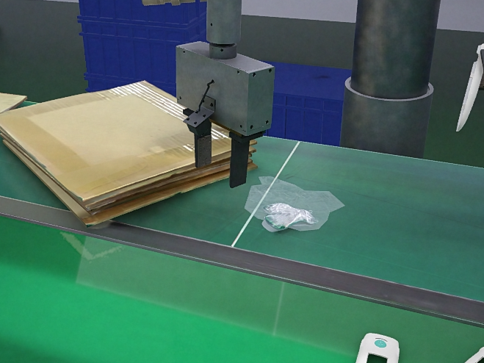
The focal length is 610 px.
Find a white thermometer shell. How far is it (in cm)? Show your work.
Position in the image: (391, 350)
Edges: (360, 347), (398, 347)
Apparent size = 398 - 360 = 38 px
True size ≈ 4.0 cm
Distance from the camera = focal length · true size / apparent size = 610 · 4.0 / 38 = 64.2 cm
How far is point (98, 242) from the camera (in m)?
0.834
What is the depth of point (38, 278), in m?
0.766
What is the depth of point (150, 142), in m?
0.993
